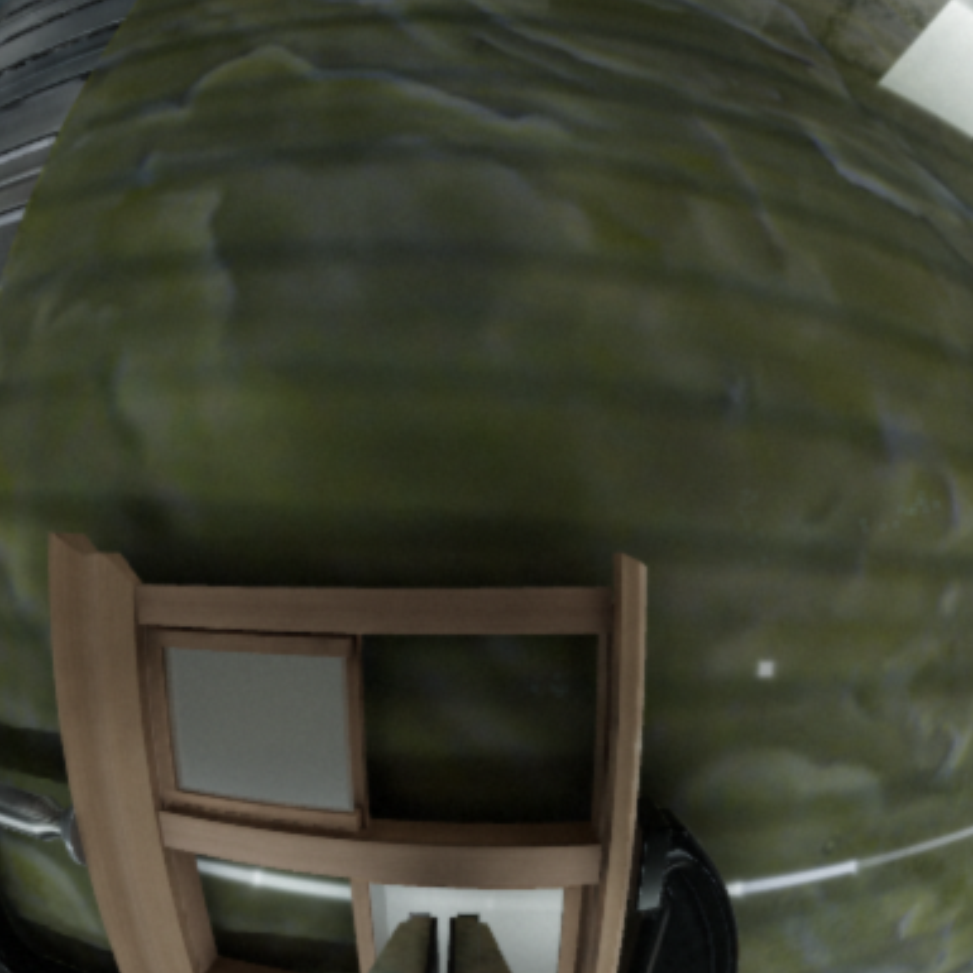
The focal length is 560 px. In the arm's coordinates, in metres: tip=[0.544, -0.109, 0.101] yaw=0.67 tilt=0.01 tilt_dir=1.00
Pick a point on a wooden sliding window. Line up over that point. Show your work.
Wooden sliding window: at (271, 774)
Where the gripper would land: (446, 903)
Error right in the picture: about -0.044 m
Error up in the picture: about 0.033 m
Picture right, in the arm's axes = (cos(yaw), sin(yaw)) = (cos(0.67), sin(0.67)) = (0.784, 0.621)
Picture up, in the arm's axes = (-sin(yaw), cos(yaw)) = (-0.621, 0.784)
Move = error right * picture right + error up * picture up = -0.044 * (0.784, 0.621) + 0.033 * (-0.621, 0.784) = (-0.055, -0.001) m
New position = tip + move = (0.544, -0.109) + (-0.055, -0.001) = (0.489, -0.110) m
Distance to move = sqrt((-0.055)^2 + (-0.001)^2) = 0.055 m
Already lined up (within 0.02 m)? 0.055 >= 0.02, so no
